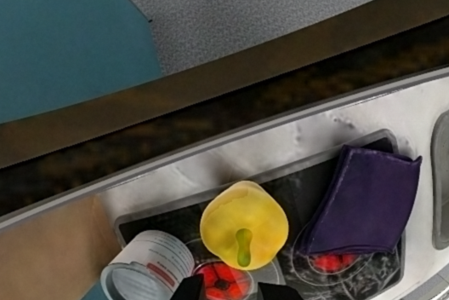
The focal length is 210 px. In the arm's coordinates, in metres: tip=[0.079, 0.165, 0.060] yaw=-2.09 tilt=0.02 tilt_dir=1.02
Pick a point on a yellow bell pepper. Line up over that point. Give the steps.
Yellow bell pepper: pixel (257, 229)
Where the gripper would land: (234, 267)
Offset right in the picture: about 0.012 m
Offset up in the picture: about 0.029 m
Picture right, in the arm's axes = (cos(yaw), sin(yaw)) = (cos(-2.09), sin(-2.09)) = (-0.496, -0.868)
Picture up, in the arm's axes = (-sin(yaw), cos(yaw)) = (0.868, -0.496)
Move = offset right * picture right + offset up * picture up = 0.012 * (-0.496, -0.868) + 0.029 * (0.868, -0.496) = (0.019, -0.025) m
Target = tip + move = (0.079, 0.165) + (0.019, -0.025) = (0.098, 0.140) m
Distance to move = sqrt(0.019^2 + (-0.025)^2) = 0.031 m
Lined up before the move (within 0.02 m)? 0.031 >= 0.02, so no
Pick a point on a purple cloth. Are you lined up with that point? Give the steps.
Purple cloth: pixel (357, 225)
Where the gripper would land: (234, 267)
Offset right in the picture: about 0.101 m
Offset up in the picture: about 0.004 m
Picture right, in the arm's axes = (cos(yaw), sin(yaw)) = (cos(-2.09), sin(-2.09)) = (-0.496, -0.868)
Picture up, in the arm's axes = (-sin(yaw), cos(yaw)) = (0.868, -0.496)
Move = offset right * picture right + offset up * picture up = 0.101 * (-0.496, -0.868) + 0.004 * (0.868, -0.496) = (-0.047, -0.090) m
Target = tip + move = (0.079, 0.165) + (-0.047, -0.090) = (0.032, 0.075) m
Distance to move = sqrt((-0.047)^2 + (-0.090)^2) = 0.102 m
Lined up (within 0.02 m)? 0.102 >= 0.02, so no
